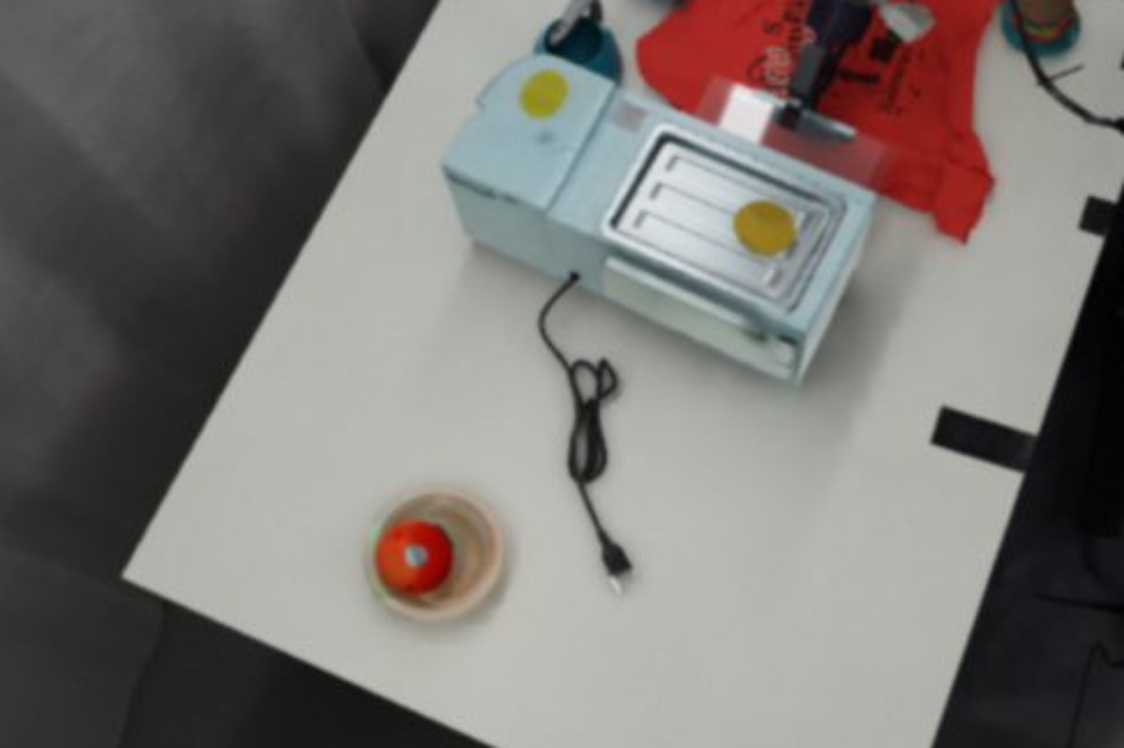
The red toy fruit and the burger patty differ in depth, and the closer of them is the red toy fruit.
The estimated length of the grey griddle tray is 0.23 m.
A gripper closing on the red toy fruit needs an opening of about 0.08 m.
